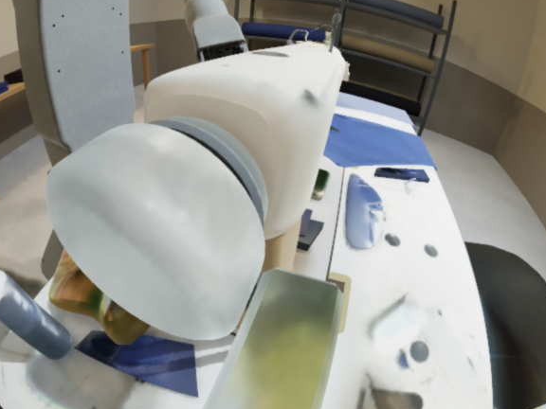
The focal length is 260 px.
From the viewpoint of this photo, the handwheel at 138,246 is 5.5 cm away.
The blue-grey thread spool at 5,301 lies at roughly 9.8 cm from the camera.
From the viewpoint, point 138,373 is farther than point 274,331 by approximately 10.8 cm.
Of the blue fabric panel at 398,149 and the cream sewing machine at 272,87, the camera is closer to the cream sewing machine.
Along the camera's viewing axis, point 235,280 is 7.0 cm out.
